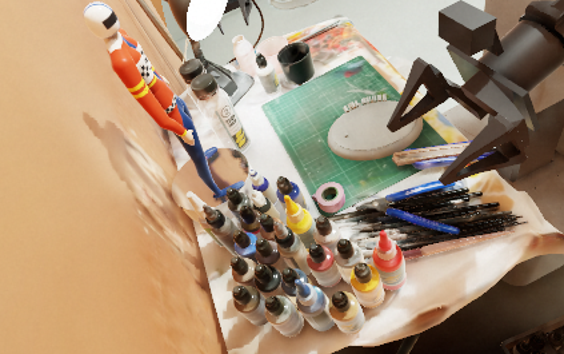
Which one is deeper in the image, the clear bottle @ x=227, y=131 or the paintbrush @ x=411, y=246?
the clear bottle
Guess how far the yellow-orange paint bottle @ x=371, y=289 is from the lens. Answer in cm.
43.6 centimeters
The paintbrush @ x=411, y=246 to the small plastic bottle @ x=242, y=54, how far? Answer in cm.
50.2 centimeters
Please report the distance between the lens and the point at x=108, y=34. Answer in cm.
41.3 centimeters
What's the distance between the point at x=559, y=23 and the clear bottle @ x=227, y=131? Answer in cm.
46.4 centimeters
Looking at this photo, is the point at x=490, y=83 farther from the camera than the small plastic bottle @ x=242, y=54?
nope
